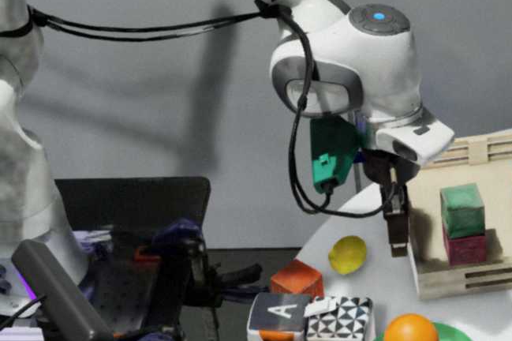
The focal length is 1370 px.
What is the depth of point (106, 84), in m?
2.928
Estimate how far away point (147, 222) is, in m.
2.116
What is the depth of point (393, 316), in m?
1.941
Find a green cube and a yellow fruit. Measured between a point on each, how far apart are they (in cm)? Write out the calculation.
Green cube: at (468, 199), depth ≈ 195.2 cm
Yellow fruit: at (340, 258), depth ≈ 198.4 cm
Gap across the image ≈ 20.1 cm
Depth gap = 198.4 − 195.2 = 3.2 cm
Straight-line distance = √(gap across the image² + depth gap²) = √(20.1² + 3.2²) = 20.4 cm
